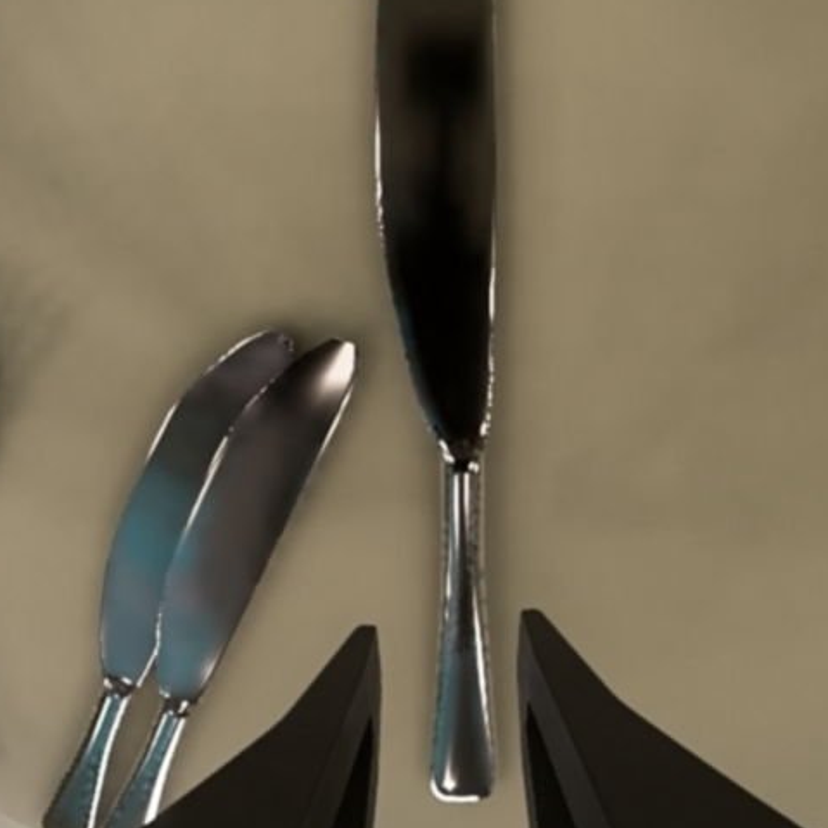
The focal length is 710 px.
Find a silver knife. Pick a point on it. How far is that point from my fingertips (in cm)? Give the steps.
Where the fingertips would meet: at (448, 645), depth ~ 11.2 cm
Silver knife: at (436, 0), depth ~ 9.9 cm
Ahead = object depth - fingertip depth = 9.9 - 11.2 = -1.3 cm
Right of the fingertips ~ -0.2 cm
Down from the fingertips ~ -10.2 cm
Total distance = sqrt(ahead**2 + right**2 + down**2) = sqrt((-1.3)**2 + (-0.2)**2 + (-10.2)**2) = 10.3 cm
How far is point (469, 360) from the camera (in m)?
0.12
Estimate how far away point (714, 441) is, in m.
0.14
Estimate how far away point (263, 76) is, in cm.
10.7
